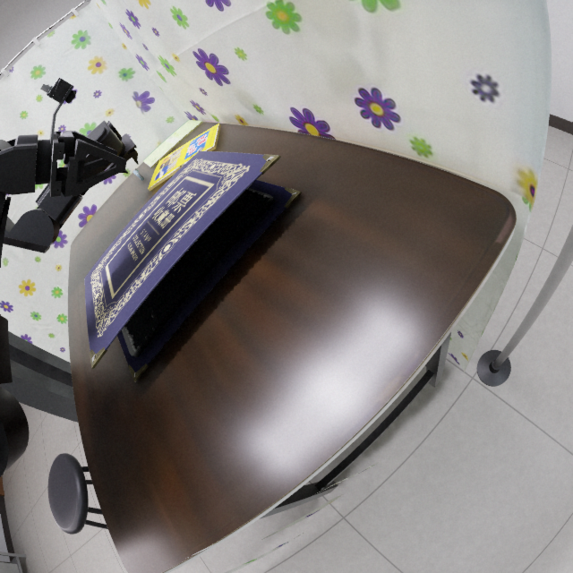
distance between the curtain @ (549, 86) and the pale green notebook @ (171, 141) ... 94.6 cm
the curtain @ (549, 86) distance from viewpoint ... 11.3 cm
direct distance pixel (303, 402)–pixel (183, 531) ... 18.4 cm
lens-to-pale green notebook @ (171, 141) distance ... 80.4 cm
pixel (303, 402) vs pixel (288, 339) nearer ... pixel (303, 402)
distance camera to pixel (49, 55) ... 46.7 cm
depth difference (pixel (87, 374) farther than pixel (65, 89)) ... 17.9 cm
